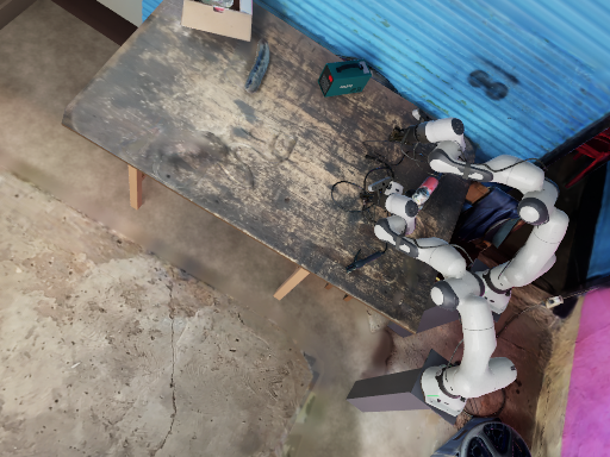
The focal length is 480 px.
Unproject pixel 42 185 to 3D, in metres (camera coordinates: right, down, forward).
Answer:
(-1.537, -0.254, 2.799)

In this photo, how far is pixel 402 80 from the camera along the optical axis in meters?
2.665

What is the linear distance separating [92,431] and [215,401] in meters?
0.626

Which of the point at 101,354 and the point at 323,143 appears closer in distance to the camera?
the point at 323,143

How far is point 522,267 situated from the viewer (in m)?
1.941

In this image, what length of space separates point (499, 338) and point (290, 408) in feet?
5.229

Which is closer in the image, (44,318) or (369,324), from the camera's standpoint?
(44,318)

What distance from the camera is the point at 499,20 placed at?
84.79 inches

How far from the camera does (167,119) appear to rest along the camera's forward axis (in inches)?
85.64

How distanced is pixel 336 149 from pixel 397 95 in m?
0.555

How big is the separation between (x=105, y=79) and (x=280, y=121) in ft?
2.684

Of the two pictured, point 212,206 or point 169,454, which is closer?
point 212,206

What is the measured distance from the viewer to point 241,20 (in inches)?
93.66

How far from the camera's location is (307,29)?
2.684 meters

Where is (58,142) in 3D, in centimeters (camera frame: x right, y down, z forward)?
(-150.2, -52.7, 292.2)

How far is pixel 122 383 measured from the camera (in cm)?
254.7

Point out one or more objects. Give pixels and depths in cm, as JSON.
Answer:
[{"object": "dark cylinder", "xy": [254, 82], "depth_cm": 232.2}, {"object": "green welding machine", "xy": [350, 82], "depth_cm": 244.3}]

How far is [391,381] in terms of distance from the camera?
2.433m
